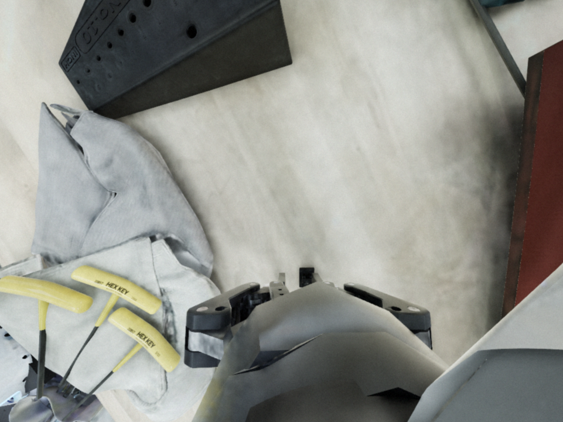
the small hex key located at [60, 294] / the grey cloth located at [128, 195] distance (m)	0.098
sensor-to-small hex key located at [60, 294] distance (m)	0.160
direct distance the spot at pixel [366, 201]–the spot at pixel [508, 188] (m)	0.145
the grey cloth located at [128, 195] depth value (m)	0.174
